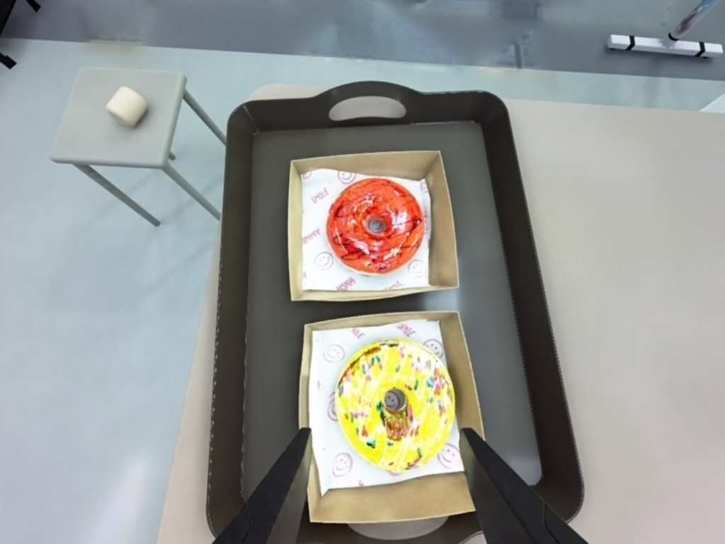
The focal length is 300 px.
- Say whether the red glazed donut located at (362, 207) is less than 30 cm from the pincer tips.
= Yes.
- Say whether the yellow donut located at (425, 426) is less than 6 cm from the pincer tips.
= No.
- Say whether the brown cardboard box located at (442, 208) is less than 10 cm from the pincer tips.
= No.
- Say whether the spot at (309, 199) is less than 20 cm from the pincer tips.
= No.
